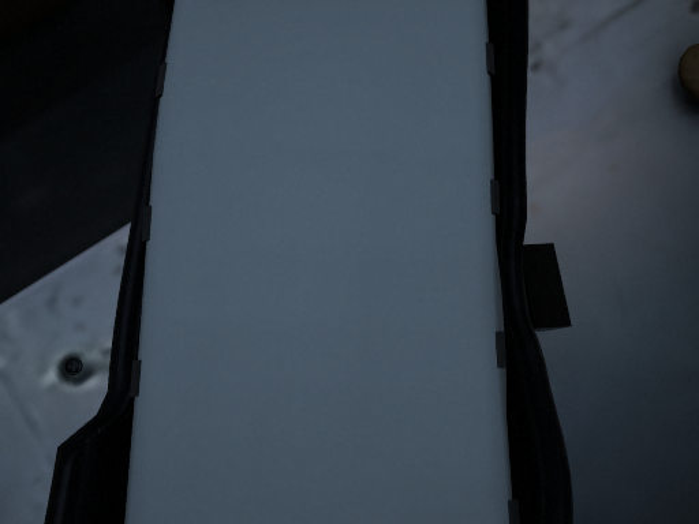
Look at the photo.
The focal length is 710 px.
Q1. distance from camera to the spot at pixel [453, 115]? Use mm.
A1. Approx. 61 mm

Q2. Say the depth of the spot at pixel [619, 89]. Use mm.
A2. Approx. 254 mm

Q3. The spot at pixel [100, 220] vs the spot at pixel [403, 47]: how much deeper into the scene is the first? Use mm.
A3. Approx. 191 mm

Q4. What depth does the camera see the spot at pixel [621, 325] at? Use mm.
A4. Approx. 236 mm

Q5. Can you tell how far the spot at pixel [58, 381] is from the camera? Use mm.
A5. Approx. 226 mm

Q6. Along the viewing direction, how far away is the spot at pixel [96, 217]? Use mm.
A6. Approx. 253 mm

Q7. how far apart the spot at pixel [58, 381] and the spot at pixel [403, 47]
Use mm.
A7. Approx. 199 mm

